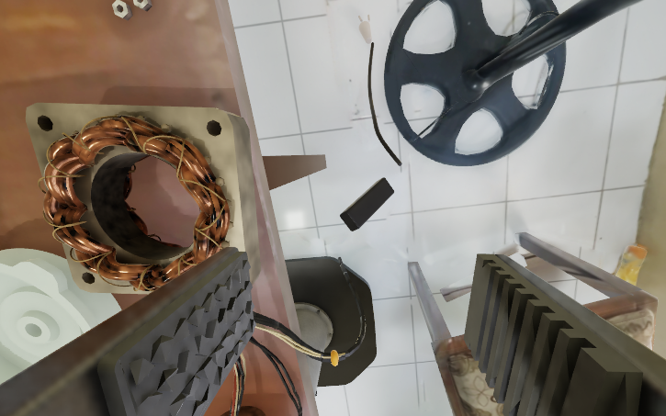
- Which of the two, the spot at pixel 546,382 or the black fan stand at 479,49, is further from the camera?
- the black fan stand at 479,49
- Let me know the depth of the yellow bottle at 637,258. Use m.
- about 0.781 metres
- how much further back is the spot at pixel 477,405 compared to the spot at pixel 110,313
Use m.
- about 0.291 metres
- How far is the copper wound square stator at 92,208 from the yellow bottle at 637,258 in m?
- about 1.261 metres
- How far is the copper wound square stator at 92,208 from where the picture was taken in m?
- about 0.159 metres
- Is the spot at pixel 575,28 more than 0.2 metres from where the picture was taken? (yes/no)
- yes
